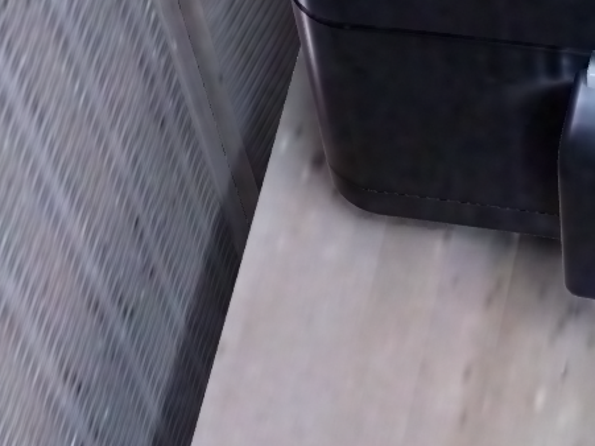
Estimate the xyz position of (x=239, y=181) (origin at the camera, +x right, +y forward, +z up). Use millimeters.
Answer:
(-34, 1263, 24)

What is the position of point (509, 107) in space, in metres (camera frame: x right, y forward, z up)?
(0.094, 0.976, 0.051)

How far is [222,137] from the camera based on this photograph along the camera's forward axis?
1218 mm

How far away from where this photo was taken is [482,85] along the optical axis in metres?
0.955

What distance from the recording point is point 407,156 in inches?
40.14

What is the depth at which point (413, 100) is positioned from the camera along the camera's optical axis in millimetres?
978

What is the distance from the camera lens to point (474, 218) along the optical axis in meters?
1.054

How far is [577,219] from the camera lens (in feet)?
3.085

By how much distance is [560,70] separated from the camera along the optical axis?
0.932m

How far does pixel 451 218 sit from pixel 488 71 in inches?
5.13

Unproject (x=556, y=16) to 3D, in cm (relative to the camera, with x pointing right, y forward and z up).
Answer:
(10.6, 90.2, 8.5)

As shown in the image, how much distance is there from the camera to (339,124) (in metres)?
1.014

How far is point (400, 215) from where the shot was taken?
1069mm
